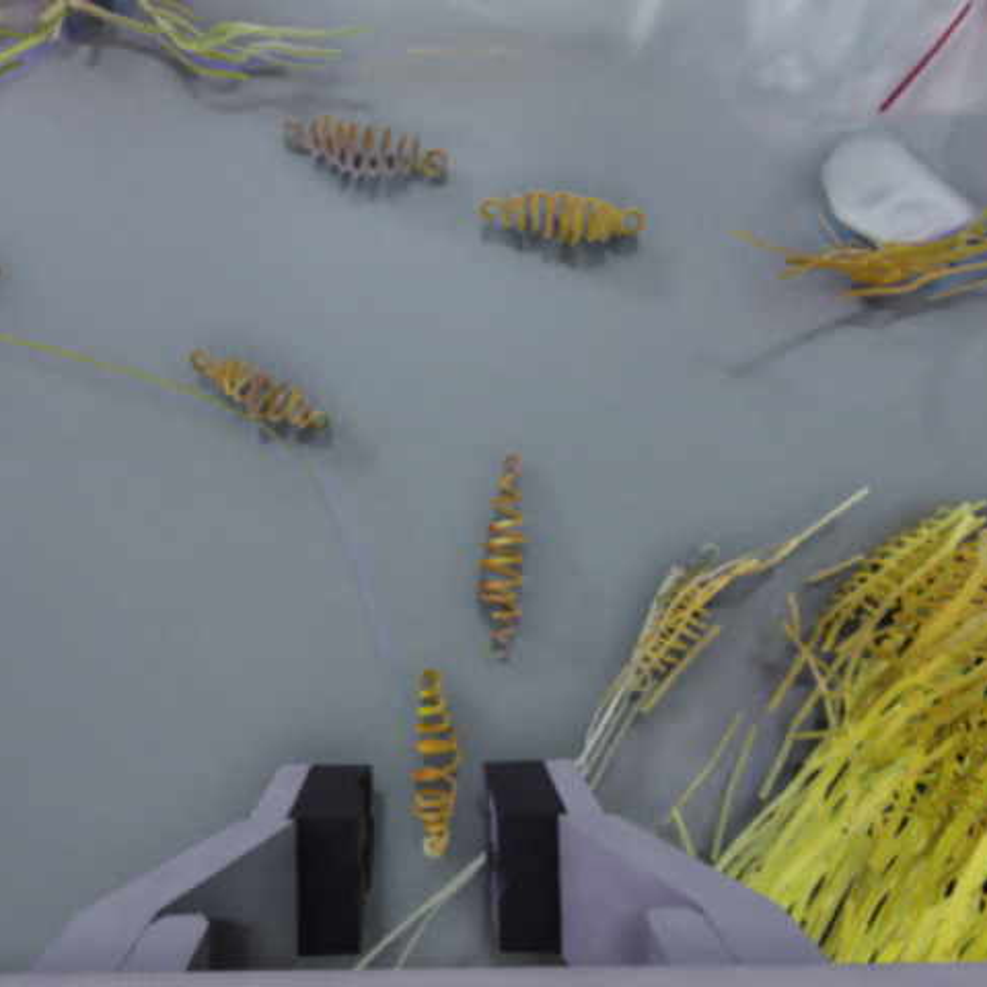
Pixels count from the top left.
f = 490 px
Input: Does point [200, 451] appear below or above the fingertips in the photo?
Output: above
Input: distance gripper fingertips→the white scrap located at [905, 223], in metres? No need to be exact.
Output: 0.14 m
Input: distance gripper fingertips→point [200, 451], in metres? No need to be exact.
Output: 0.08 m
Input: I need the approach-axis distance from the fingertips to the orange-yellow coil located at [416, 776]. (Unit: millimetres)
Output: 6 mm
